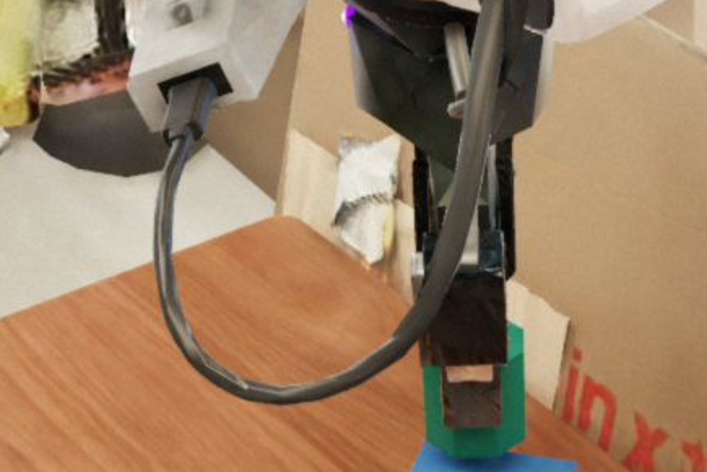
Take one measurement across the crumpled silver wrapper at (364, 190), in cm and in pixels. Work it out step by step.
Actual size ≈ 5.1 cm
Endpoints: (358, 250), (370, 141)
Size in the image = √((370 - 358)² + (250 - 141)²) = 110 px
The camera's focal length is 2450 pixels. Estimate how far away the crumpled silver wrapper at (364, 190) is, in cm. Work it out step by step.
Distance from the camera = focal length · actual size / size in the image = 2450 · 5.1 / 110 = 113.6 cm
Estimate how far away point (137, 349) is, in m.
1.069
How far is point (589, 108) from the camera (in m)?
0.997
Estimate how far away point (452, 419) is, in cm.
88.7
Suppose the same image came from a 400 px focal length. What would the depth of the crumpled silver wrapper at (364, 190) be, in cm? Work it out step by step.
Distance from the camera = focal length · actual size / size in the image = 400 · 5.1 / 110 = 18.5 cm
